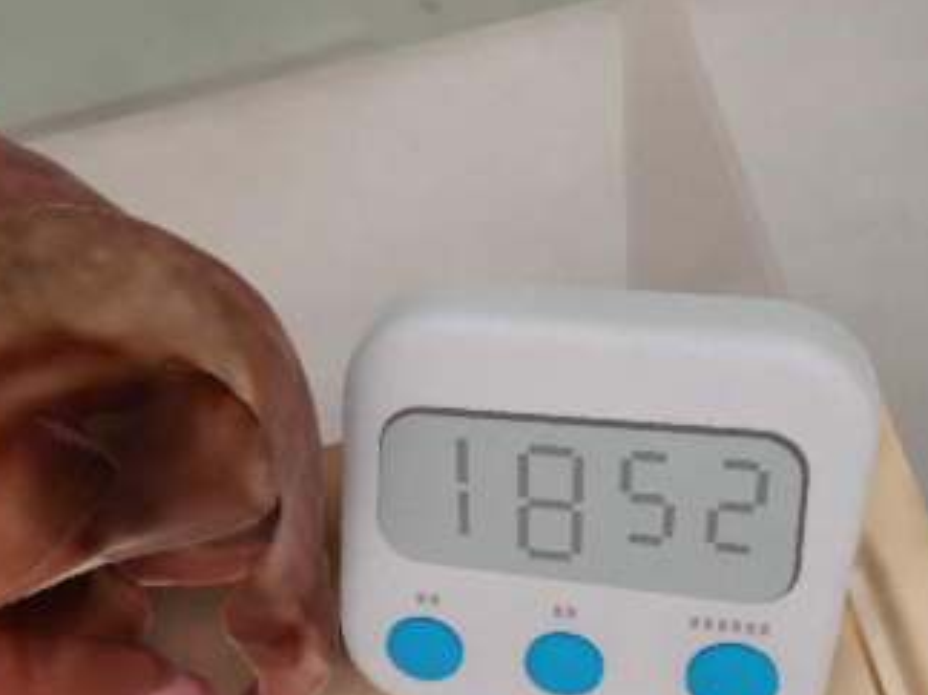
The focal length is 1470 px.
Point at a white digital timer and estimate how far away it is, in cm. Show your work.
Position in the image: (736, 443)
Opposite edges: (342, 496), (858, 536)
Size in pixels = sqrt((858 - 342)^2 + (536 - 496)^2) = 518 px
Physical size: about 5.9 cm
Distance = focal length * physical size / size in pixels = 1470 * 5.9 / 518 = 16.7 cm
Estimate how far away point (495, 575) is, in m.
0.174
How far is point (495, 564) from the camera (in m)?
0.172
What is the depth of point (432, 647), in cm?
18.0
